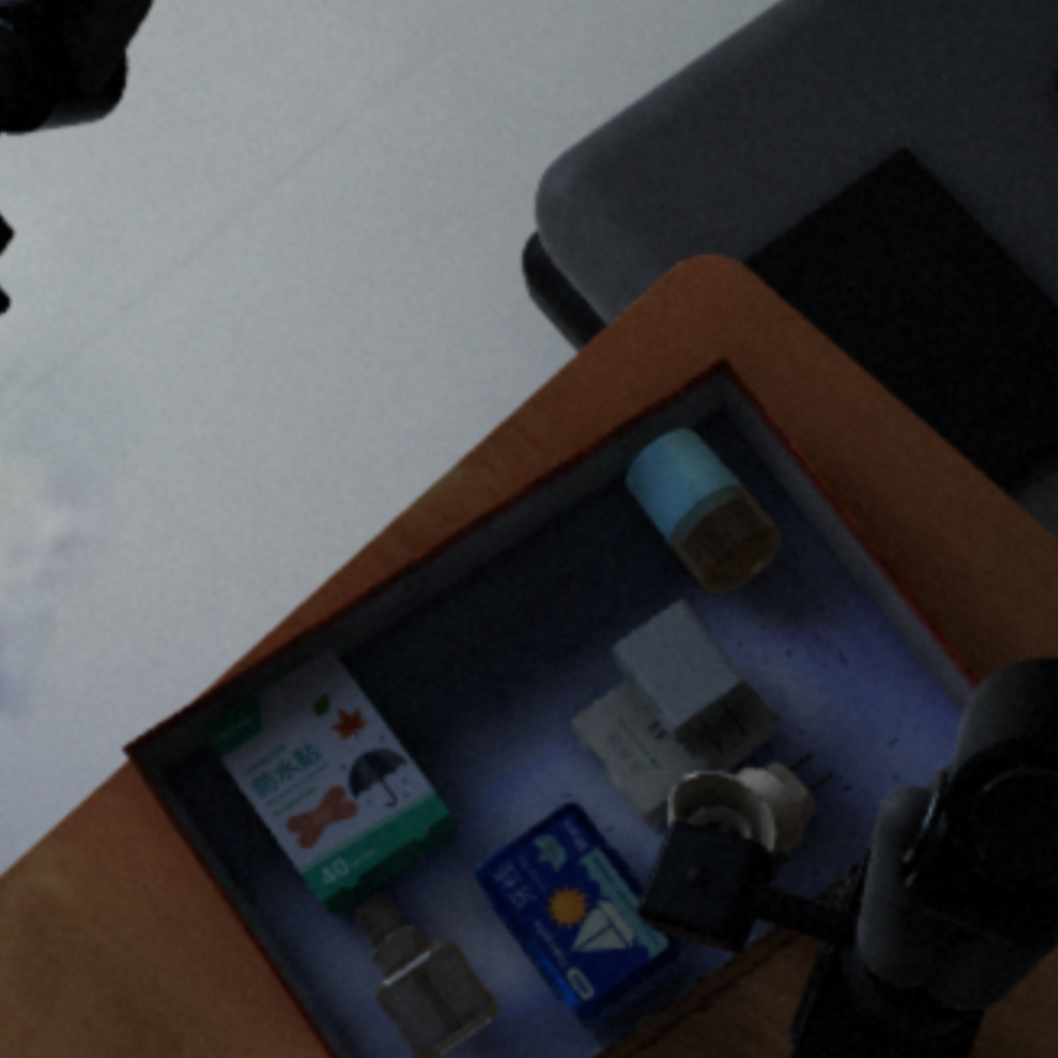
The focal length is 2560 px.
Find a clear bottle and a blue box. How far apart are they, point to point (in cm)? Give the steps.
Clear bottle: at (420, 972), depth ≈ 109.4 cm
Blue box: at (578, 940), depth ≈ 109.6 cm
Difference in the image plane ≈ 6.9 cm
Depth difference = 109.6 - 109.4 = 0.2 cm
Total distance = √(difference in the image plane² + depth difference²) = √(6.9² + 0.2²) = 6.9 cm
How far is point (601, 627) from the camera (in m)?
1.176
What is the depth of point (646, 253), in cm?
145.2
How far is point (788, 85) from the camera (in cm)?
148.7
